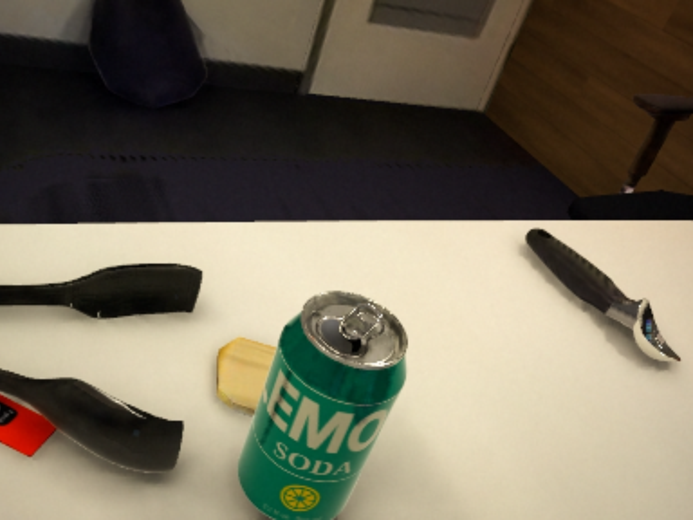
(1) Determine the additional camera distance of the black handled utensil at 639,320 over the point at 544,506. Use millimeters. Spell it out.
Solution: one hundred eighty-six millimetres
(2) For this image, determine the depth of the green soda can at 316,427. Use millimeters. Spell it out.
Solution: three hundred thirty-nine millimetres
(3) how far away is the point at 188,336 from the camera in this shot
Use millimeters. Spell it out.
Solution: four hundred eighty-two millimetres
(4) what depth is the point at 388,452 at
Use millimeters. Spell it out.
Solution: four hundred fifty-four millimetres
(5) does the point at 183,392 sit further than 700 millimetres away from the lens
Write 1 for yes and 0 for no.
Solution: 0
